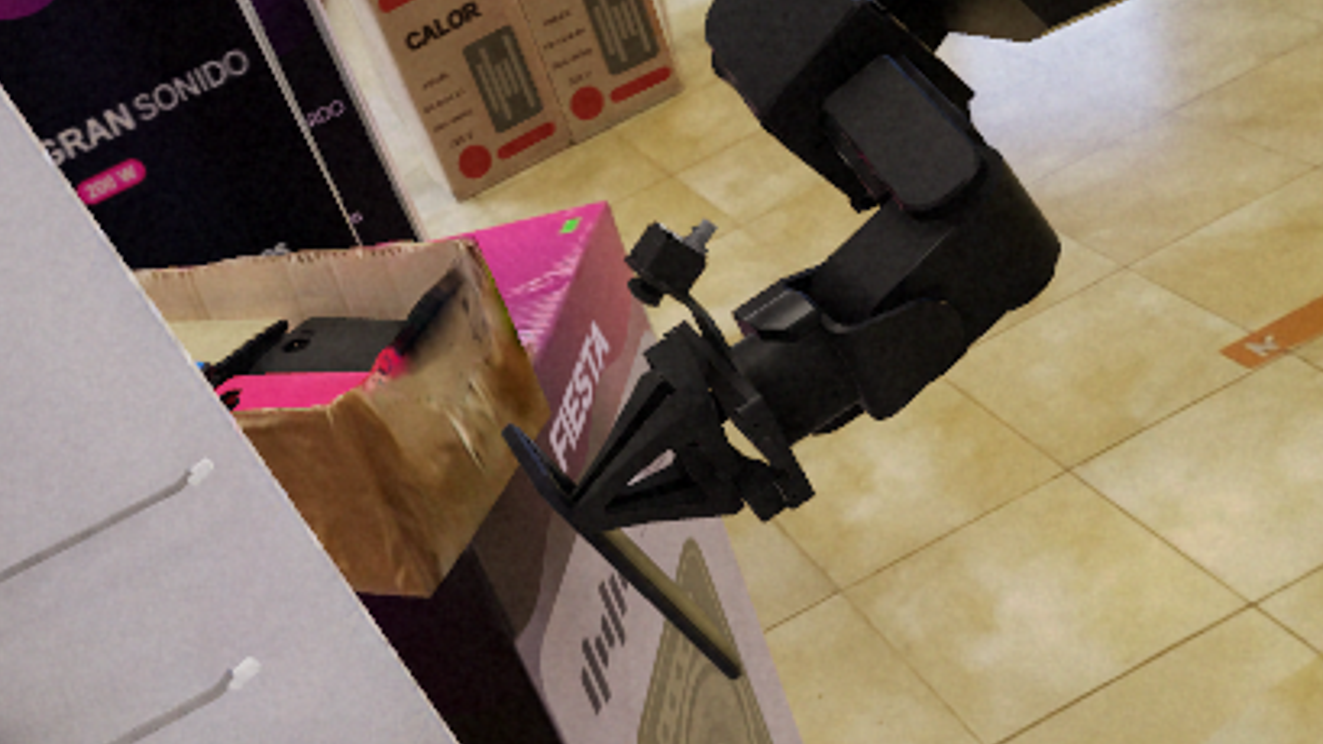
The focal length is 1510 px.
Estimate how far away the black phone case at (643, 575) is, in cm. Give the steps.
True span ≈ 18.6 cm
Edge pixels: (501, 433), (743, 675)
Span in pixels = √((743 − 501)² + (675 − 433)²) = 342 px
Depth = focal length × true span / span in pixels = 1510 × 18.6 / 342 = 82.1 cm
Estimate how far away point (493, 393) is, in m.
0.895
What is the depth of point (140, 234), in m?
1.486
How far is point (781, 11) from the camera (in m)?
0.854
